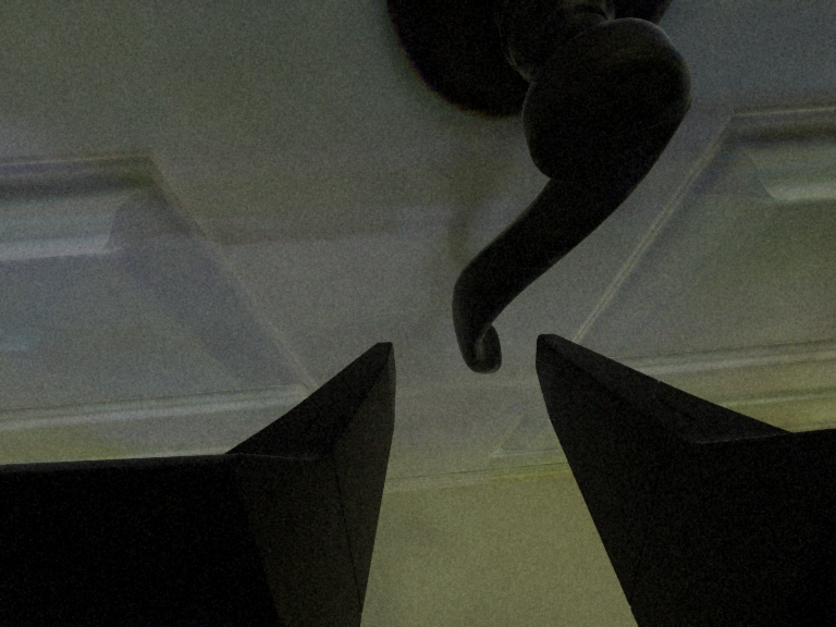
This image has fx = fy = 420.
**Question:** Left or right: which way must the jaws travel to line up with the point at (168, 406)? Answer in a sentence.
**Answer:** Relative to my fingers, the point at (168, 406) is on my left.

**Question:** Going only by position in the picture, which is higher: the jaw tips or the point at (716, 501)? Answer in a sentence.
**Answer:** In the picture, the jaw tips appear higher than the point at (716, 501).

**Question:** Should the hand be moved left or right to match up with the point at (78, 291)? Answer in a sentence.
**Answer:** The point at (78, 291) is positioned to the gripper's left.

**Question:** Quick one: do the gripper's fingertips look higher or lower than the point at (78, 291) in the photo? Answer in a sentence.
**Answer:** The gripper's fingertips are lower in the photo.

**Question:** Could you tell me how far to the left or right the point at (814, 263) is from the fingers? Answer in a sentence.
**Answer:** The side offset from the fingertips to the point at (814, 263) works out to 18.9 cm right.

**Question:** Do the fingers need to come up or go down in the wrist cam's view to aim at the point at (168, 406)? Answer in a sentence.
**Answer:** In the camera picture, the vertical way to aim at the point at (168, 406) is down.

